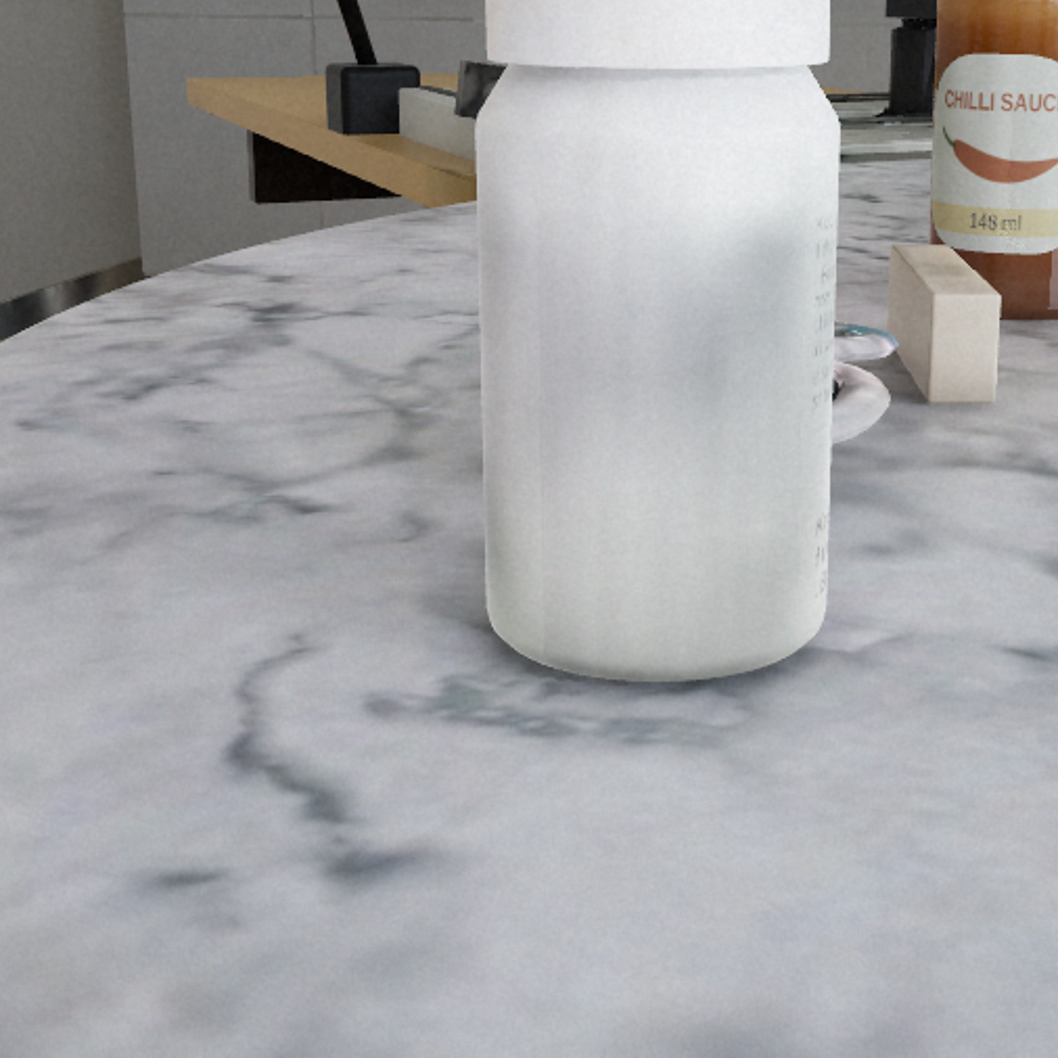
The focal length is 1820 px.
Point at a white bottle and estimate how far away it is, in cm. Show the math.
Pixel: (716, 256)
Endpoints: (481, 371), (832, 374)
Size in pixels = √((832 - 481)² + (374 - 371)²) = 351 px
True size ≈ 4.8 cm
Distance = focal length × true size / size in pixels = 1820 × 4.8 / 351 = 24.9 cm
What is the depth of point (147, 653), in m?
0.261
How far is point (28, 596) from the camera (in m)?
0.284
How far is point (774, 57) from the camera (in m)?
0.232
